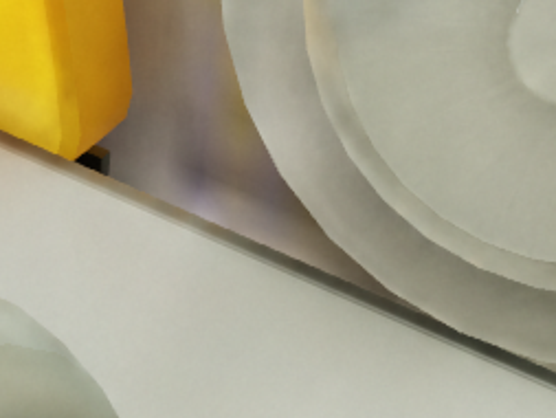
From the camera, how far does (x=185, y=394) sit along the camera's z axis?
1.602 feet

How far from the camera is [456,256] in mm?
476

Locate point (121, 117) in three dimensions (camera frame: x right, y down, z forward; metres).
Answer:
(-0.017, -0.010, 0.507)

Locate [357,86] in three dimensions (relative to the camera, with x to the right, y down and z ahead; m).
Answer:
(0.008, -0.012, 0.460)

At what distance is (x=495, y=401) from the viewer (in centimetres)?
47.7

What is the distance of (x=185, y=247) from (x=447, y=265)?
1.21 inches

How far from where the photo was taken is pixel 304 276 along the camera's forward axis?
0.487 m

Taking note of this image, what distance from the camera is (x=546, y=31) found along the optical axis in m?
0.443

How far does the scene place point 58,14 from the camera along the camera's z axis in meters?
0.490

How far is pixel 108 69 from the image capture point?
500mm

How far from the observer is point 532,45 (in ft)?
1.456

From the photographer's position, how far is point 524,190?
0.455 m

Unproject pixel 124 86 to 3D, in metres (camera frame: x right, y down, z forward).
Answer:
(-0.016, -0.013, 0.504)

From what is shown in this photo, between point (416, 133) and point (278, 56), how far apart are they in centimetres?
2.7
